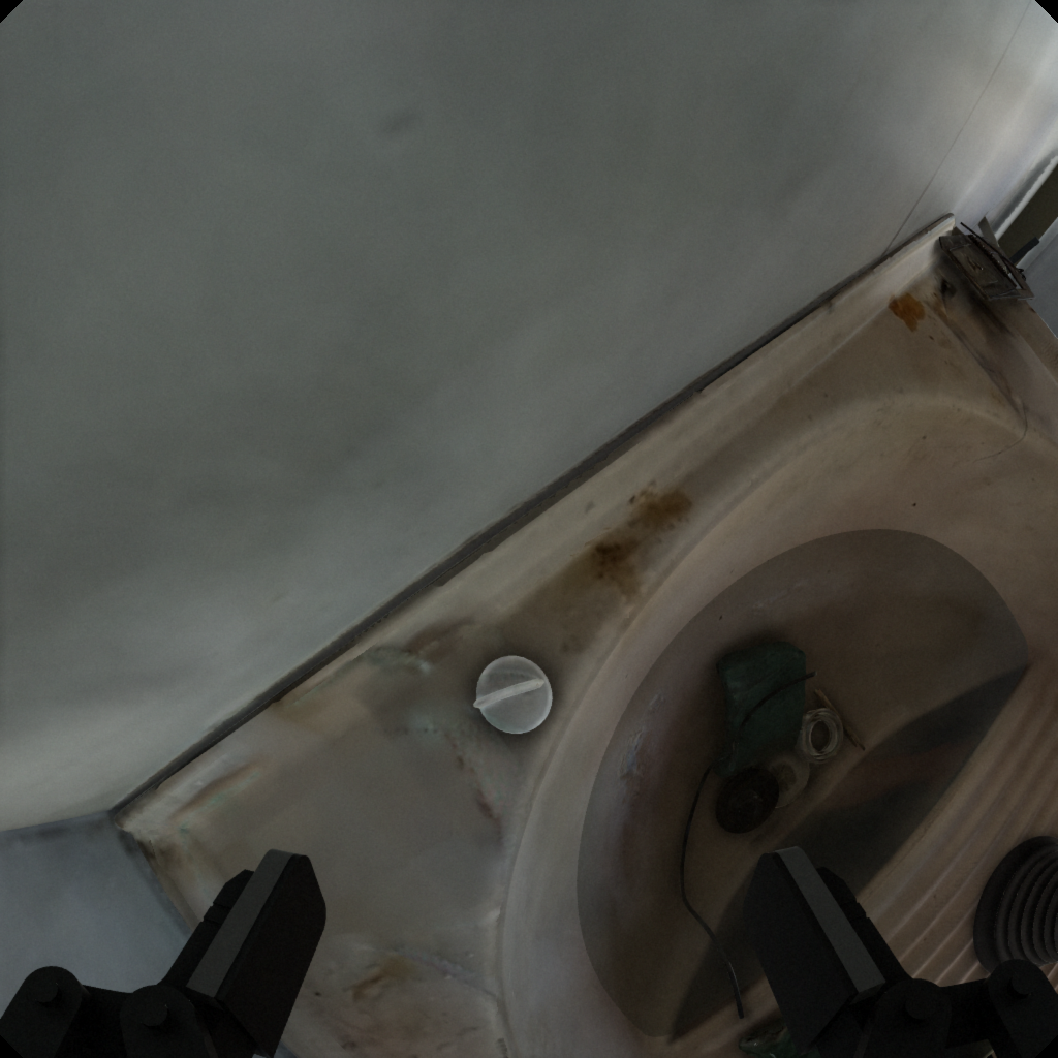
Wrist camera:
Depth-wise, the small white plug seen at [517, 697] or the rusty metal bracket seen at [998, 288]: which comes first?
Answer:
The small white plug is in front.
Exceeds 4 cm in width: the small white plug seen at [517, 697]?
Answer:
nope
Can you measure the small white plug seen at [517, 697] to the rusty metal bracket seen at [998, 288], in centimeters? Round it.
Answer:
About 37 cm apart.
